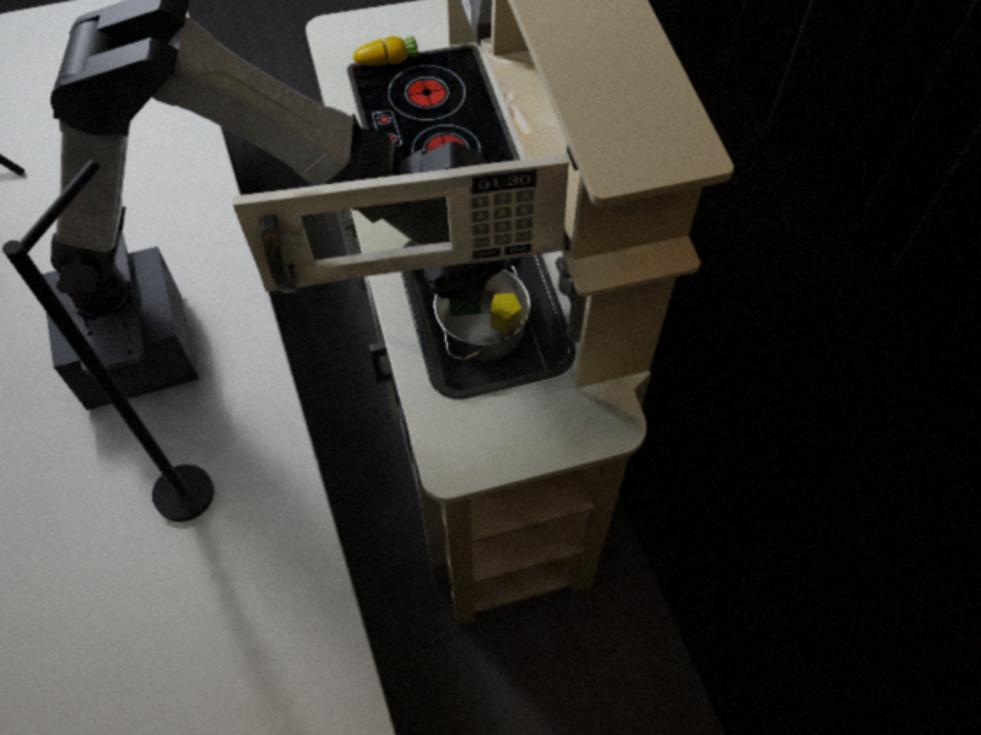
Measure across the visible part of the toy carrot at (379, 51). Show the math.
True size: about 9.0 cm
Endpoints: (353, 54), (416, 47)
Size in the image = sqrt((416 - 353)^2 + (54 - 47)^2) = 63 px
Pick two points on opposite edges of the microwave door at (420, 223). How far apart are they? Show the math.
True size: about 27.7 cm
Endpoints: (248, 246), (566, 205)
Size in the image = sqrt((566 - 248)^2 + (246 - 205)^2) = 321 px
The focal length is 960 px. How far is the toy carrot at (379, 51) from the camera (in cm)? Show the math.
Depth = focal length * true size / size in the image = 960 * 9.0 / 63 = 137.1 cm
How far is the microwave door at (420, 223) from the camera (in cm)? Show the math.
Depth = focal length * true size / size in the image = 960 * 27.7 / 321 = 82.8 cm
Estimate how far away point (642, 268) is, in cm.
91.2
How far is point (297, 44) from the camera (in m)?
2.203
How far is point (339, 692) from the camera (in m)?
1.062
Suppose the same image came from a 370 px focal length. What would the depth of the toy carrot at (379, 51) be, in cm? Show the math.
Depth = focal length * true size / size in the image = 370 * 9.0 / 63 = 52.9 cm
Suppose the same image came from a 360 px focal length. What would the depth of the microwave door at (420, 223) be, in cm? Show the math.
Depth = focal length * true size / size in the image = 360 * 27.7 / 321 = 31.1 cm
